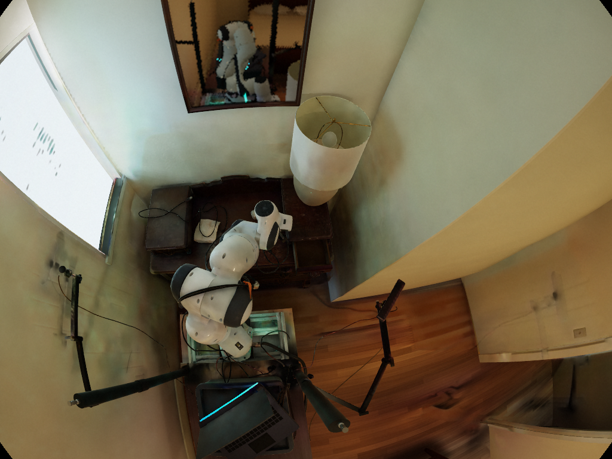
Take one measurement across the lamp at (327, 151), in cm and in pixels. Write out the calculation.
True size: about 26.7 cm
Opposite edges: (291, 147), (361, 155)
Apparent size = sqrt((361 - 291)^2 + (155 - 147)^2) = 70 px
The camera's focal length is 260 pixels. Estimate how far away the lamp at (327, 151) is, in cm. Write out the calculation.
Depth = focal length * true size / apparent size = 260 * 26.7 / 70 = 99.2 cm
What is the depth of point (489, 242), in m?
1.024
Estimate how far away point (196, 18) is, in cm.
55.4
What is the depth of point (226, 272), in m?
0.604
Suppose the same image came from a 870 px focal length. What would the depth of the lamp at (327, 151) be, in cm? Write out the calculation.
Depth = focal length * true size / apparent size = 870 * 26.7 / 70 = 331.8 cm
